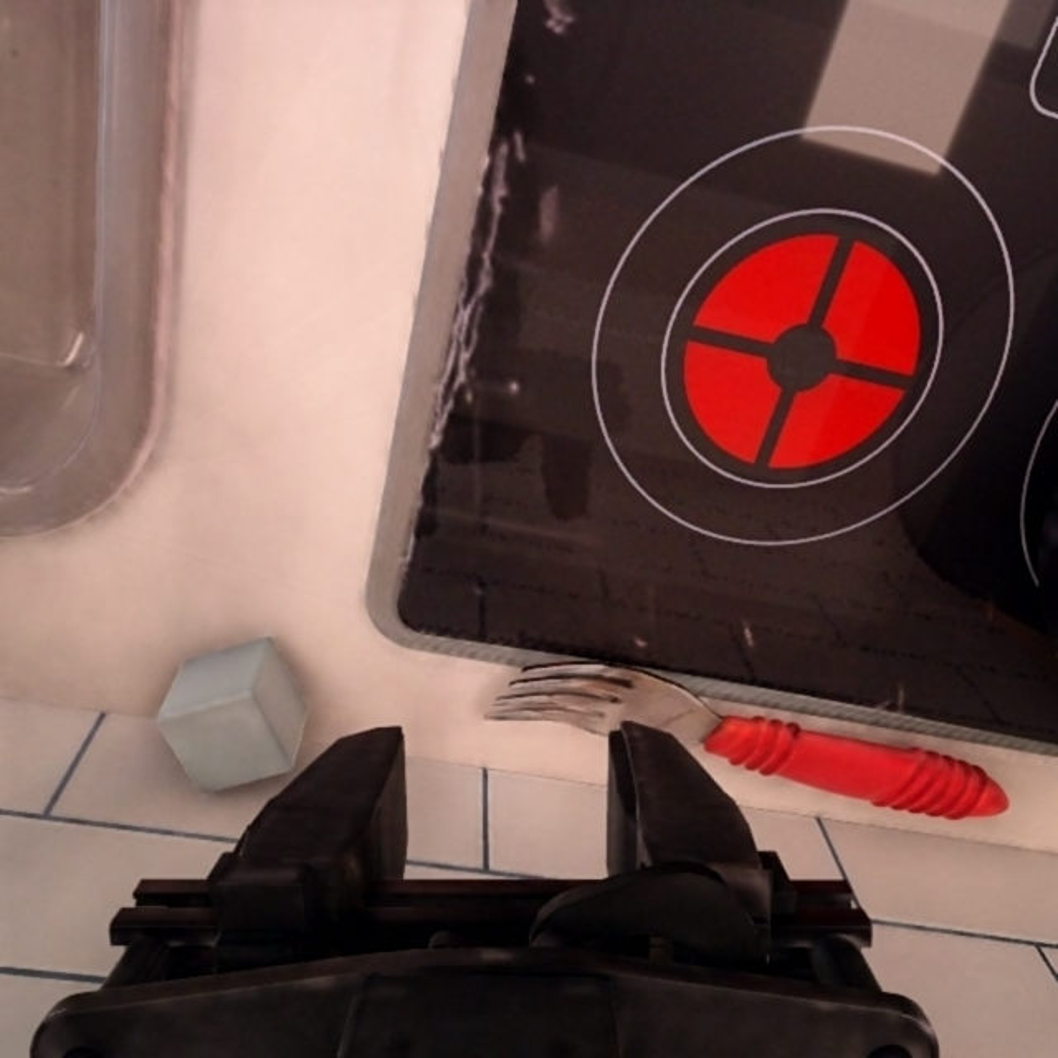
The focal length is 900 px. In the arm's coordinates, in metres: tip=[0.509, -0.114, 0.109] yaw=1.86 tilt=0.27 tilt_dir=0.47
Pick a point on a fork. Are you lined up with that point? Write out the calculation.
Fork: at (842, 771)
Spot straight below the gripper: (497, 602)
Gap right in the image ≈ 0.090 m
Gap up in the image ≈ -0.051 m
Image right, in the arm's axes = (cos(yaw), sin(yaw)) = (cos(1.86), sin(1.86)) = (-0.285, 0.958)
Image up, in the arm's axes = (-sin(yaw), cos(yaw)) = (-0.958, -0.285)
Move = gap right * image right + gap up * image up = 0.090 * (-0.285, 0.958) + (-0.051) * (-0.958, -0.285) = (0.023, 0.101) m
New position = tip + move = (0.509, -0.114) + (0.023, 0.101) = (0.532, -0.013) m
Length of the move = sqrt(0.023^2 + 0.101^2) = 0.104 m
Lined up (within 0.02 m)? 0.104 >= 0.02, so no
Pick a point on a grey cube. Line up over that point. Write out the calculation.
Grey cube: at (215, 696)
Spot straight below the gripper: (497, 602)
Gap right in the image ≈ -0.065 m
Gap up in the image ≈ -0.012 m
Image right, in the arm's axes = (cos(yaw), sin(yaw)) = (cos(1.86), sin(1.86)) = (-0.285, 0.958)
Image up, in the arm's axes = (-sin(yaw), cos(yaw)) = (-0.958, -0.285)
Move = gap right * image right + gap up * image up = -0.065 * (-0.285, 0.958) + (-0.012) * (-0.958, -0.285) = (0.030, -0.059) m
New position = tip + move = (0.509, -0.114) + (0.030, -0.059) = (0.539, -0.173) m
Length of the move = sqrt(0.030^2 + (-0.059)^2) = 0.066 m
Lined up to begin with (within 0.02 m)? 0.066 >= 0.02, so no
